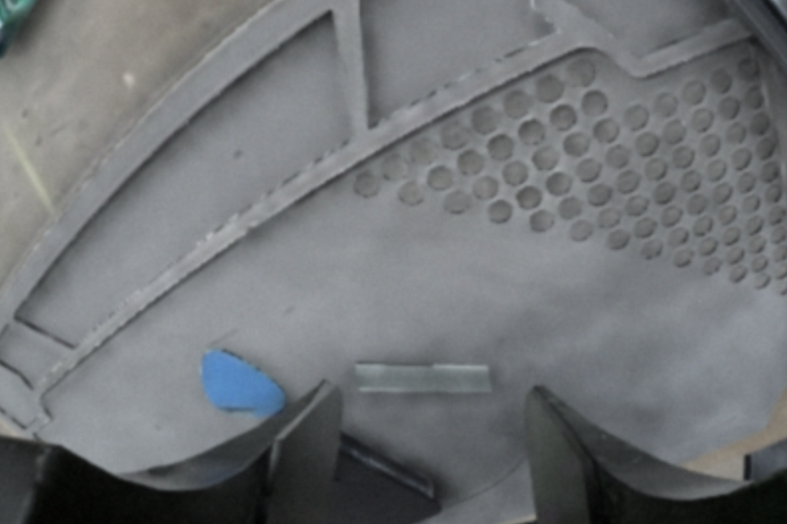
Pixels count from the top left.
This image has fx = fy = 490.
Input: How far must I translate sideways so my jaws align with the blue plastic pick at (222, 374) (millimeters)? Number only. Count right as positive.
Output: -70
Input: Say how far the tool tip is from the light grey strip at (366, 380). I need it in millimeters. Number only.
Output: 22
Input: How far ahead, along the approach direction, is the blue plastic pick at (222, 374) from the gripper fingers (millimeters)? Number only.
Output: 7
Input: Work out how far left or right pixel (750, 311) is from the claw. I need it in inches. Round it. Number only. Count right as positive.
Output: 4
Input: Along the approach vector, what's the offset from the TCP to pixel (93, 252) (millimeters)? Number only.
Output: 16
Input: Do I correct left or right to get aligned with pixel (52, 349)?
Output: left
